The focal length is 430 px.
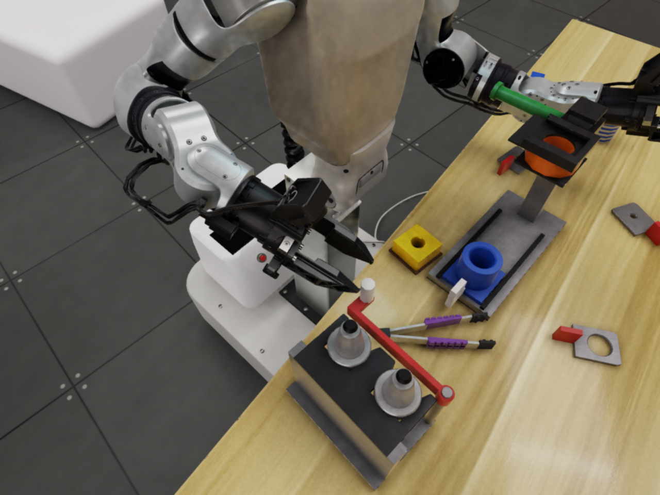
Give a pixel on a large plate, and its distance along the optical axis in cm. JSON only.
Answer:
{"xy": [579, 346], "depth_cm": 52.5}

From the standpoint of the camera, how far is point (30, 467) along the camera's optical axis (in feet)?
3.710

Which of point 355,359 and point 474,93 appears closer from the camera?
point 355,359

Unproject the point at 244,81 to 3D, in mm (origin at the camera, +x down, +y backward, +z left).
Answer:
(-823, -2126, 425)

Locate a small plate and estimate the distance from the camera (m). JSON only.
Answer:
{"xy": [640, 221], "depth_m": 0.636}

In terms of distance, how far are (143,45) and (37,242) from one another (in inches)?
38.77

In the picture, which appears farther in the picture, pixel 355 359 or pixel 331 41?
pixel 331 41

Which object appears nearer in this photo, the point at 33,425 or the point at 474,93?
the point at 474,93

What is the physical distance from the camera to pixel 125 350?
4.320 ft

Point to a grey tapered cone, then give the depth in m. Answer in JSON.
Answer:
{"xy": [402, 392], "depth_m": 0.366}

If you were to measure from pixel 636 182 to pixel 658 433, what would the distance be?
39.9 centimetres

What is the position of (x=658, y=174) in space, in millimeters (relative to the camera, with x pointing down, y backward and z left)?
(-120, -700, -535)

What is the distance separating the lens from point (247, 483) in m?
0.448

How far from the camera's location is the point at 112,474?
1.119 metres

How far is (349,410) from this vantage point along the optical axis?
0.393m

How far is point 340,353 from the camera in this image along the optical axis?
41.4 cm

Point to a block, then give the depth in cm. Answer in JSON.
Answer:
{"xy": [414, 254], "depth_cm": 58.1}

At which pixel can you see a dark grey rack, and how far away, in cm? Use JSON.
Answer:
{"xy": [358, 433], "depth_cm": 40.3}

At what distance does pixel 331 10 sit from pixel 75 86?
5.649 feet

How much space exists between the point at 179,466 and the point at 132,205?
0.981m

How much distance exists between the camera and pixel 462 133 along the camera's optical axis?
187.8 cm

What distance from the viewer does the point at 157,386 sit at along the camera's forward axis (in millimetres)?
1250
